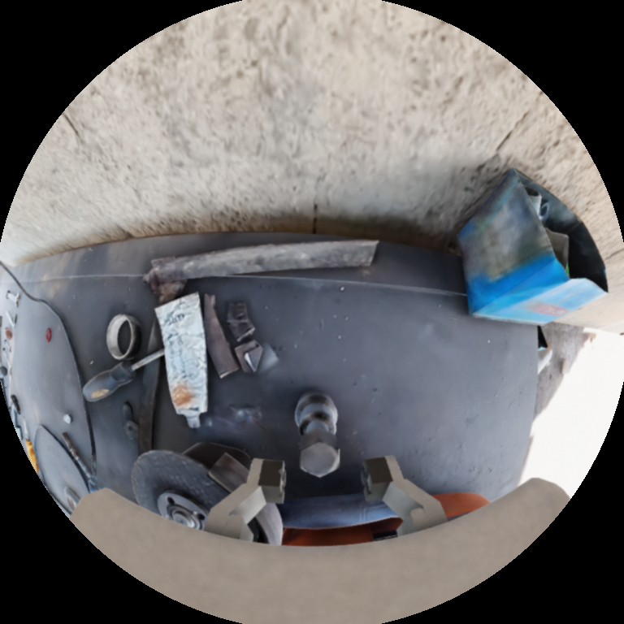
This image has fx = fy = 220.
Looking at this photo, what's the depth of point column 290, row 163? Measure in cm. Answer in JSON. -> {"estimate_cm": 17.6}
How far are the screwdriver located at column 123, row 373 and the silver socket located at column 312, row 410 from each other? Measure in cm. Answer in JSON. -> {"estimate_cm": 20.5}
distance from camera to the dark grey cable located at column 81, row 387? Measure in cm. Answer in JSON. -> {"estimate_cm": 17.2}
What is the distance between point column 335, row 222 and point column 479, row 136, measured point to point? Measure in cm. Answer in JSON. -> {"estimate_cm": 20.1}
